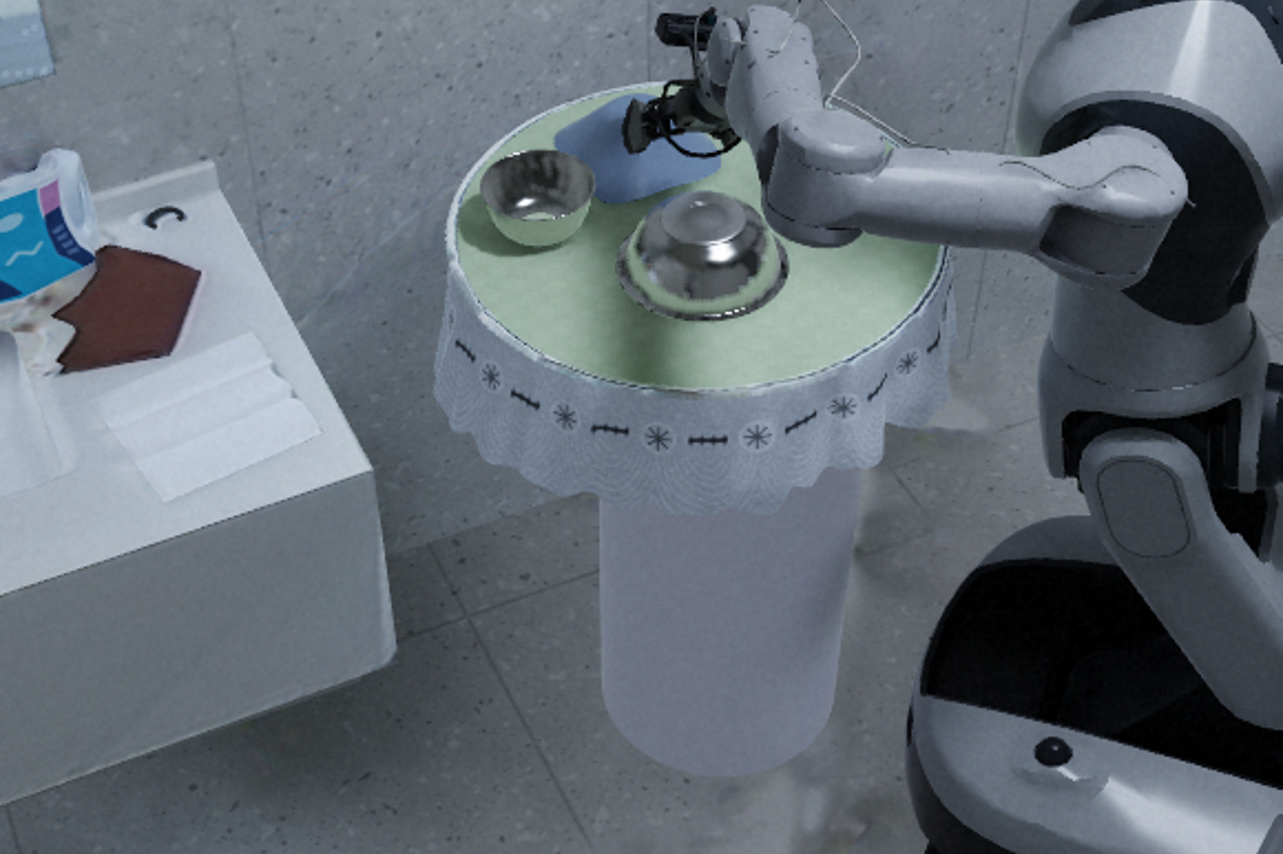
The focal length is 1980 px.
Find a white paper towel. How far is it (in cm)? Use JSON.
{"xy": [211, 425], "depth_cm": 240.2}
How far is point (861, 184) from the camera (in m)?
1.876
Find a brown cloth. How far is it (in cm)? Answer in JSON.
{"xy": [144, 324], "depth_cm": 253.5}
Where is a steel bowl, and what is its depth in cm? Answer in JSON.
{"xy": [507, 184], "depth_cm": 251.3}
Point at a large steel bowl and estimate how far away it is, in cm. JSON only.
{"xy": [669, 251], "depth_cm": 235.2}
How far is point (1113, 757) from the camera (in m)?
2.563
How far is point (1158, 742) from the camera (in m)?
2.657
